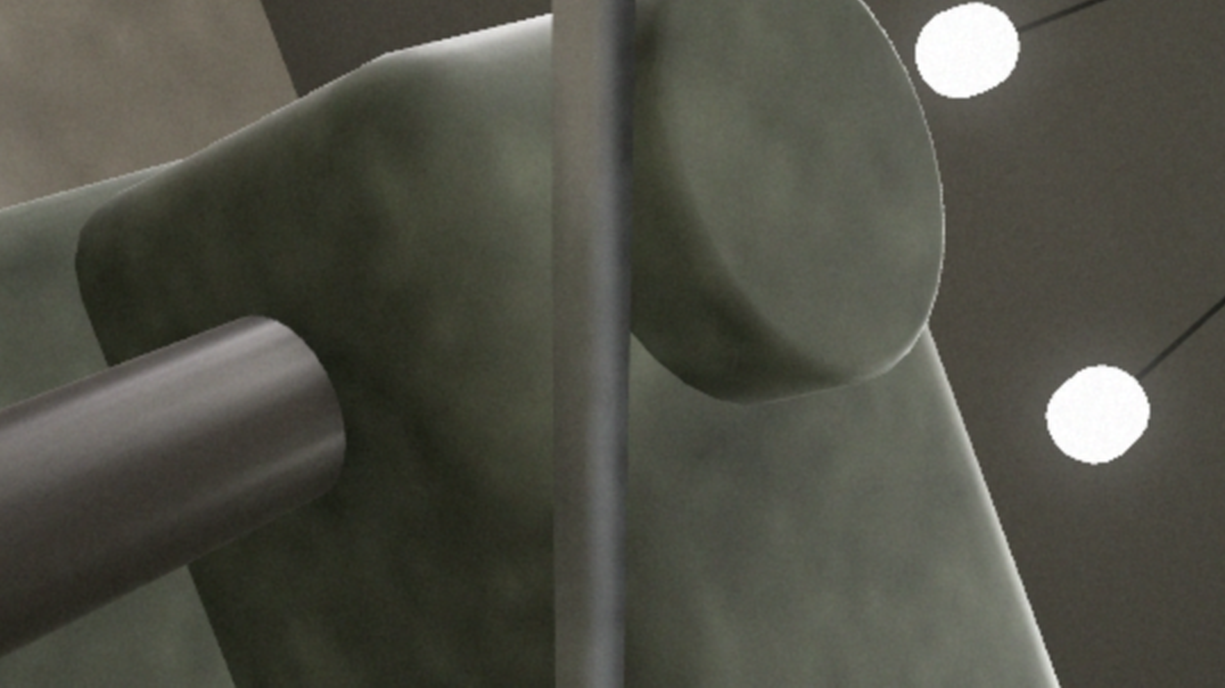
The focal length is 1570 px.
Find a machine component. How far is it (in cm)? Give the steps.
Pixel: (249, 413)
Opposite edges: (42, 394), (120, 599)
Apparent span = sqrt((120 - 42)^2 + (599 - 394)^2) = 219 px
Real span: about 7.4 cm
Distance = focal length * real span / apparent span = 1570 * 7.4 / 219 = 53.1 cm
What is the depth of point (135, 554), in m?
0.52
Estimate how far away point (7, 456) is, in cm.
49.8
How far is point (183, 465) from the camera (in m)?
0.53
